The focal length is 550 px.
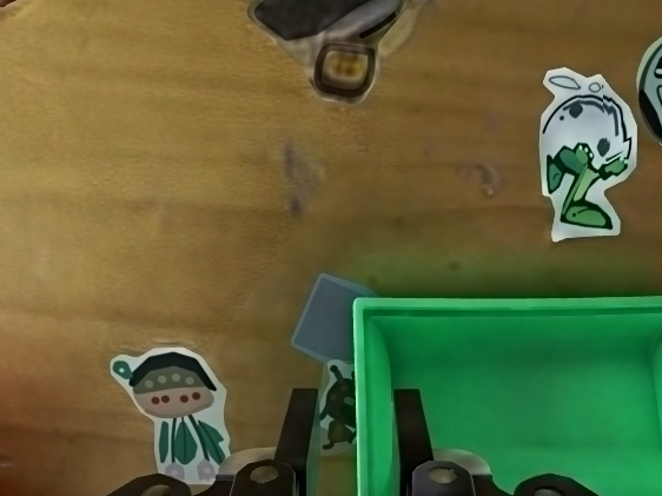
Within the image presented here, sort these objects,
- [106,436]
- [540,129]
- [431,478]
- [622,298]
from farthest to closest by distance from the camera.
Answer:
[106,436] > [540,129] > [622,298] > [431,478]

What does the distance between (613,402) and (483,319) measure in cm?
6.8

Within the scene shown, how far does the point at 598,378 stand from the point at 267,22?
0.19 meters

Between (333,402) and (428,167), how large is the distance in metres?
0.10

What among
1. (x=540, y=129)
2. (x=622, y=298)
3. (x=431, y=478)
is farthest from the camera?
(x=540, y=129)

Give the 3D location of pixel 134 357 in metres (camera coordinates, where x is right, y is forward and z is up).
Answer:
(-0.077, 0.224, -0.043)

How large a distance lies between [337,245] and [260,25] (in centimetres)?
8.5

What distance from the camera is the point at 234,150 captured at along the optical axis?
0.684 feet

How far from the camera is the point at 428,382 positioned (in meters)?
0.22

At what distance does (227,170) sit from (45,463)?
0.14m

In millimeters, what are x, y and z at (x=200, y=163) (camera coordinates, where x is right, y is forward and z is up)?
(-48, 210, 32)

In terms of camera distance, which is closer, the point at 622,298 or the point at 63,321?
the point at 622,298

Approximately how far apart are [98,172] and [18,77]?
4.2 cm

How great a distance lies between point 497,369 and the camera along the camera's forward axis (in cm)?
21.9

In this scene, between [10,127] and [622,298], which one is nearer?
[622,298]

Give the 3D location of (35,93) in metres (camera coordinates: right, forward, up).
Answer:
(-0.106, 0.206, 0.056)

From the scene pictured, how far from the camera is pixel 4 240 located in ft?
0.71

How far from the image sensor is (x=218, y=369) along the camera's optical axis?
0.739 feet

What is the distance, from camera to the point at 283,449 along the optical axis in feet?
0.39

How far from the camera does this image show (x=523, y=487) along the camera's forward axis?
0.10 meters

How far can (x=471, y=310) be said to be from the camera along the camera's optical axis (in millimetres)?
196

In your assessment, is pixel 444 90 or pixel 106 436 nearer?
pixel 444 90

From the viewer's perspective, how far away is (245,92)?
8.05 inches
